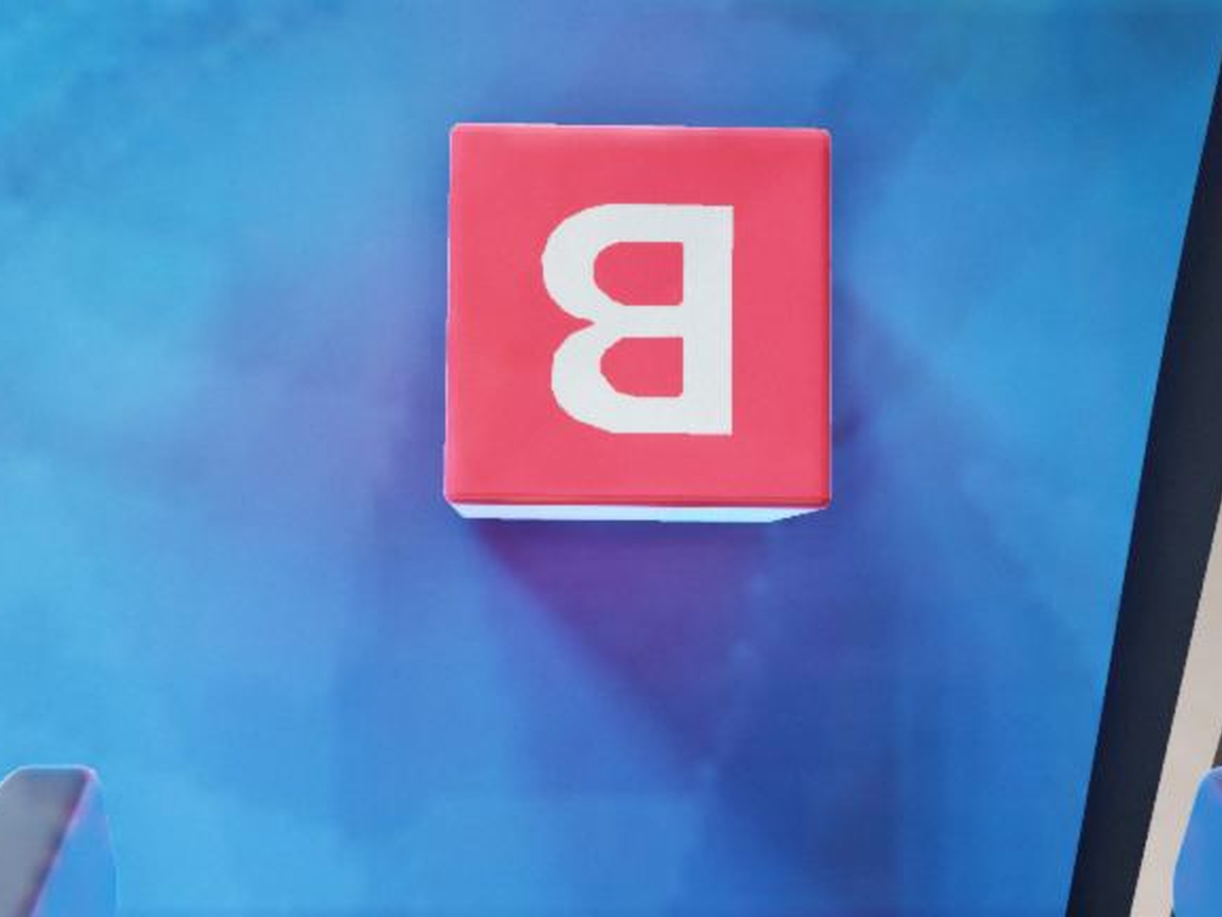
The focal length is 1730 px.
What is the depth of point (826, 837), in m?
0.161
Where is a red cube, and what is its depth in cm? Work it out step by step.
Pixel: (699, 245)
Edge pixels: (637, 519), (643, 127)
Size in the image = √((643 - 637)² + (519 - 127)²) = 392 px
True size ≈ 3.1 cm
Distance = focal length · true size / size in the image = 1730 · 3.1 / 392 = 13.7 cm
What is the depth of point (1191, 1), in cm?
16.7
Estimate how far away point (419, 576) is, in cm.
16.2
